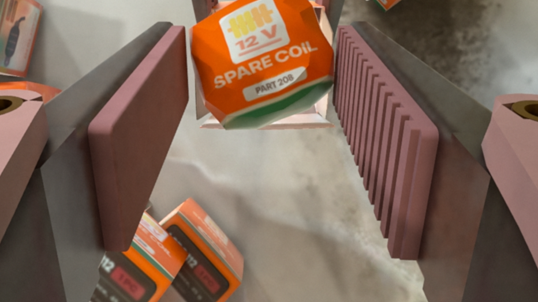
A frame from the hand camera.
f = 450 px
Query: How far does the TCP still need to travel forward to reach the level of the closed orange box located at [224, 261]? Tell me briefly.
Result: 75 millimetres more.
Query: Looking at the gripper, is the closed orange box located at [224, 261] off to its left or its right? Tell me briefly.
Result: It's left for the closed orange box located at [224, 261].
